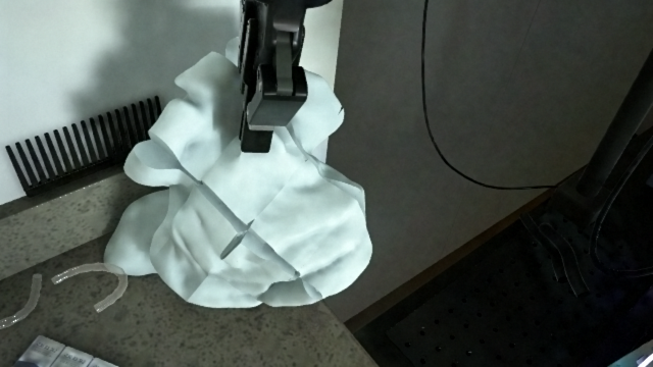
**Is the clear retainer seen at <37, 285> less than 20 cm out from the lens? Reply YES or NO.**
NO

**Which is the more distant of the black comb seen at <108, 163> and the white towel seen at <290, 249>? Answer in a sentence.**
Between the black comb seen at <108, 163> and the white towel seen at <290, 249>, the greater distance from the camera belongs to the black comb.

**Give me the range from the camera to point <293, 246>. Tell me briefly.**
From the lens, point <293, 246> is about 43.2 cm away.

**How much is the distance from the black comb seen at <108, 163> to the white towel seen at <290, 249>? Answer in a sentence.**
distance from the black comb seen at <108, 163> to the white towel seen at <290, 249> is roughly 23.4 cm

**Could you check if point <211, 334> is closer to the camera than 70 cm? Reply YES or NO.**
YES

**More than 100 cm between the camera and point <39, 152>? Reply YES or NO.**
NO

